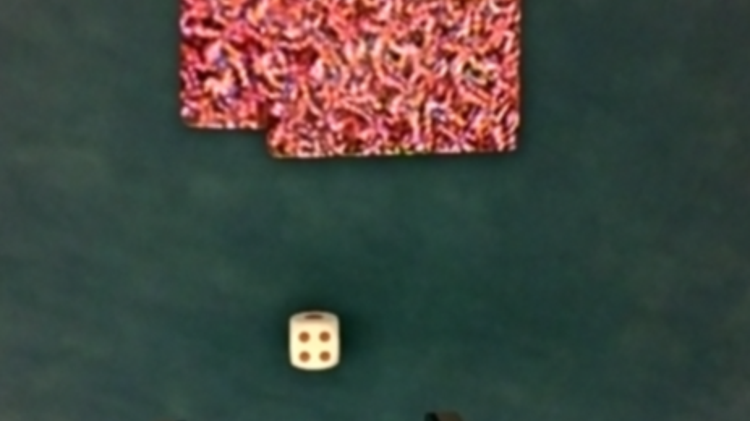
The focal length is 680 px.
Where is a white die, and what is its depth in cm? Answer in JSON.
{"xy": [308, 334], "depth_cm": 23.3}
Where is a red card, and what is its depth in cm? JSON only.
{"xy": [224, 70], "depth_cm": 22.9}
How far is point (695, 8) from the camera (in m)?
0.23
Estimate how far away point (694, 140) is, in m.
0.24
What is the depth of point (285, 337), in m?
0.25
